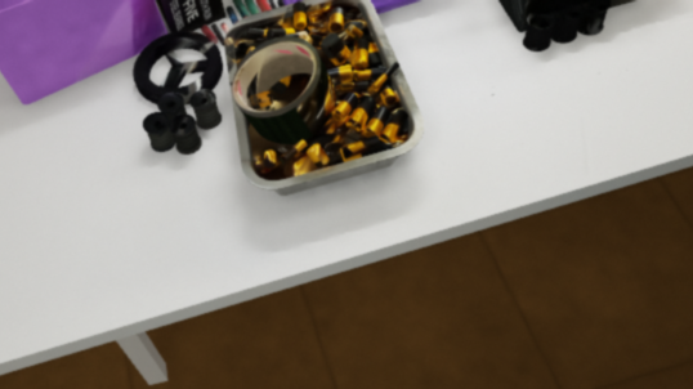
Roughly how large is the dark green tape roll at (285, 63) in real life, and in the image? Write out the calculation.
Real size ≈ 10.6 cm
Opposite edges: (259, 45), (309, 137)
Apparent size = √((309 - 259)² + (137 - 45)²) = 105 px
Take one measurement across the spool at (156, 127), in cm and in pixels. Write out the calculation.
Real size ≈ 4.4 cm
Opposite edges: (153, 112), (163, 151)
Apparent size = √((163 - 153)² + (151 - 112)²) = 40 px
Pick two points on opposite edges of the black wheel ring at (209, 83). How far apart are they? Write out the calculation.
Real size ≈ 10.8 cm
Opposite edges: (137, 88), (218, 48)
Apparent size = √((218 - 137)² + (88 - 48)²) = 90 px
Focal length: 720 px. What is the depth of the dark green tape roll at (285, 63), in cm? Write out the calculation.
Depth = focal length · real size / apparent size = 720 · 10.6 / 105 = 72.7 cm
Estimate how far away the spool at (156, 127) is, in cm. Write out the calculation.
Depth = focal length · real size / apparent size = 720 · 4.4 / 40 = 79.2 cm
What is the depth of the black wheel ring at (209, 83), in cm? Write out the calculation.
Depth = focal length · real size / apparent size = 720 · 10.8 / 90 = 86.4 cm
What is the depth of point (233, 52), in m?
0.807
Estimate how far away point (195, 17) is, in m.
0.894
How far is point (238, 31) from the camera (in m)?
0.826
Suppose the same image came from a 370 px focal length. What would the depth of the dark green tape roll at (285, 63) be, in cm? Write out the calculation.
Depth = focal length · real size / apparent size = 370 · 10.6 / 105 = 37.4 cm
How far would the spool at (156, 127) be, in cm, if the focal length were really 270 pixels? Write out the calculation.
Depth = focal length · real size / apparent size = 270 · 4.4 / 40 = 29.7 cm
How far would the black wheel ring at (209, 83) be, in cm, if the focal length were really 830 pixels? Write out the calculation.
Depth = focal length · real size / apparent size = 830 · 10.8 / 90 = 99.6 cm
